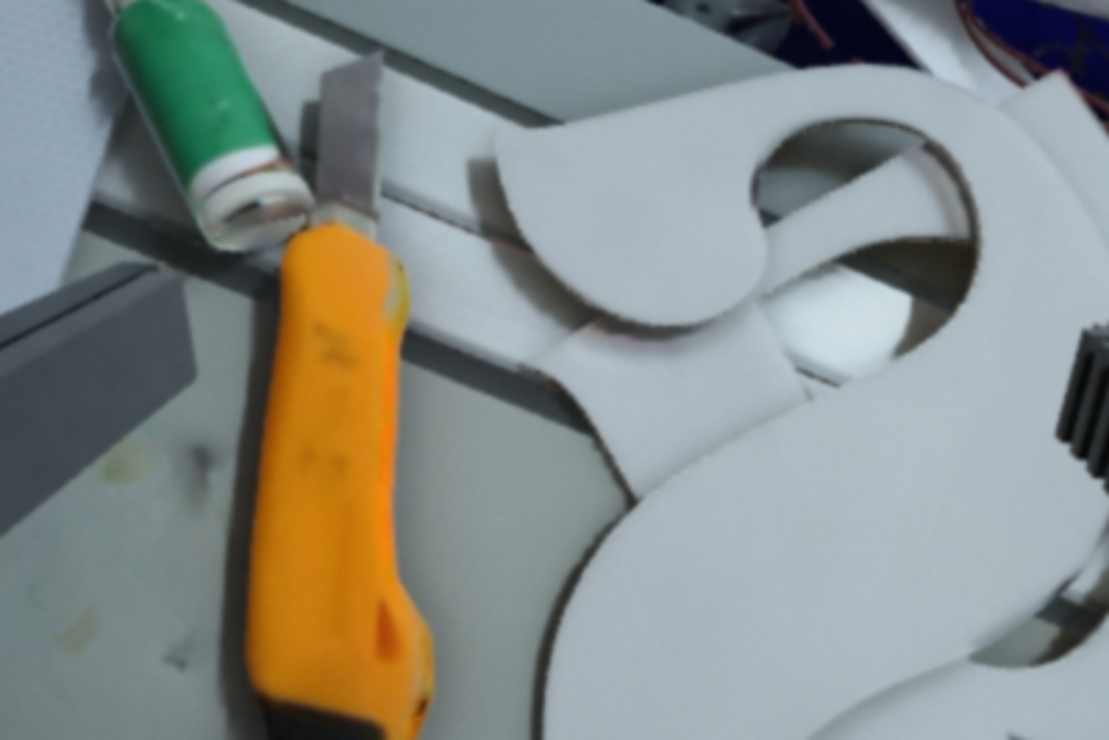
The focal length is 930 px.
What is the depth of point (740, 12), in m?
0.353
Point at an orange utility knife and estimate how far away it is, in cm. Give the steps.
Pixel: (312, 504)
Endpoints: (339, 67), (339, 730)
Span in pixels = 730 - 67 = 663 px
Real span ≈ 18.2 cm
Distance from the camera = focal length · real span / span in pixels = 930 · 18.2 / 663 = 25.5 cm
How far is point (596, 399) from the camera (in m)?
0.270
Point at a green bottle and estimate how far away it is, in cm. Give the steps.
Pixel: (251, 190)
Endpoints: (133, 98), (235, 45)
Span in pixels = √((235 - 133)² + (98 - 45)²) = 115 px
Real span ≈ 3.0 cm
Distance from the camera = focal length · real span / span in pixels = 930 · 3.0 / 115 = 24.3 cm
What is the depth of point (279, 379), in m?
0.242
